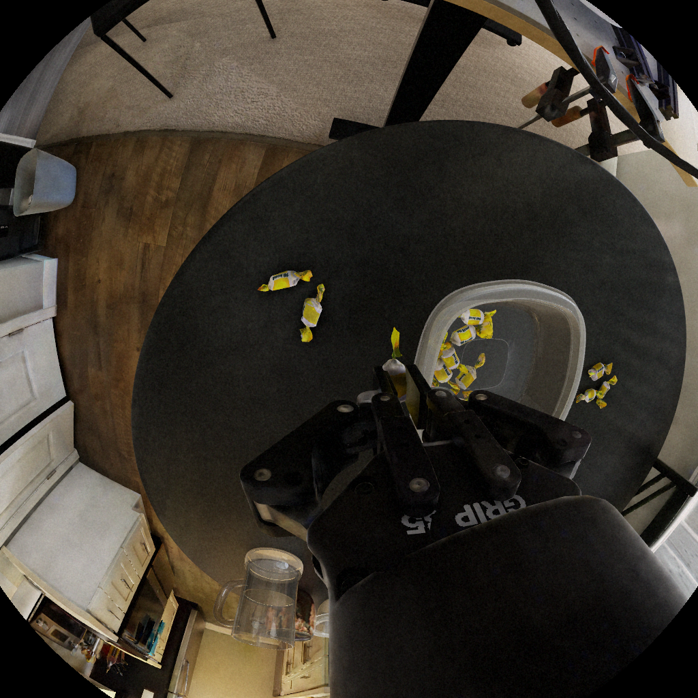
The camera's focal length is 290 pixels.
You're looking through the wrist camera. How would you move to aim straight at the clear mug at (265, 568)? Use metres.
Answer:
Approximately 0.146 m to the left and 0.336 m down.
How far ahead along the tool axis is the clear mug at (265, 568) from the TCP? Use metres.
Answer:
About 0.058 m, forward only.
